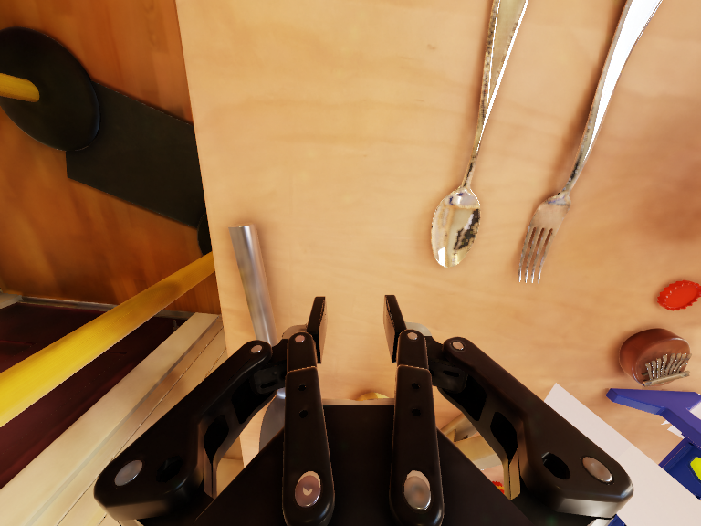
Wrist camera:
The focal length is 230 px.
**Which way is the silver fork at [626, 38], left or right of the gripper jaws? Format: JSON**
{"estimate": "right"}

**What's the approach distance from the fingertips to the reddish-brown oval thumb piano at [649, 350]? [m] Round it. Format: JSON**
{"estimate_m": 0.05}

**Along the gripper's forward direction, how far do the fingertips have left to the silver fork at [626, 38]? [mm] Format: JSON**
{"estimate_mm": 64}

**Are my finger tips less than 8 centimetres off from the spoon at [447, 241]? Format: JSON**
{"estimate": false}

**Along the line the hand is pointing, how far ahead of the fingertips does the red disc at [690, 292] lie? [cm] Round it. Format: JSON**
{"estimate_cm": 6}

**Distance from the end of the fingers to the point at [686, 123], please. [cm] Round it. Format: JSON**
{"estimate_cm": 28}

